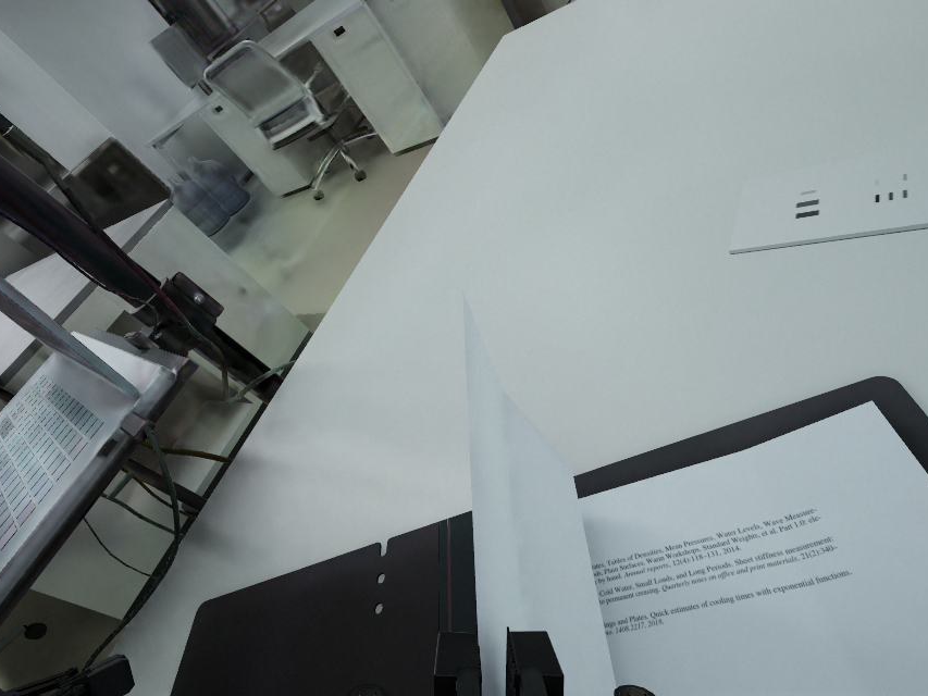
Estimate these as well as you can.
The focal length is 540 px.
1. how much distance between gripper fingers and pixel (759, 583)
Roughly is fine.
Looks like 17 centimetres.
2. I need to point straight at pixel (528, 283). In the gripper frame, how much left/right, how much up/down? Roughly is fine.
The in-plane displacement from the gripper axis to pixel (528, 283) amounts to 6 centimetres to the right and 13 centimetres up.
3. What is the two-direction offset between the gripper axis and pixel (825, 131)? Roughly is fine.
26 centimetres to the right and 23 centimetres up to line up with pixel (825, 131).
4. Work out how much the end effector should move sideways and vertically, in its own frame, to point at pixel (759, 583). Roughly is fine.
The alignment correction needed for pixel (759, 583) in the end effector's frame is 12 centimetres to the right and 3 centimetres down.
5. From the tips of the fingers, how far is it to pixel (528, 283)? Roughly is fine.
Looks like 37 centimetres.
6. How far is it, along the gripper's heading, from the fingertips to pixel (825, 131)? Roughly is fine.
Pixel (825, 131): 26 centimetres.
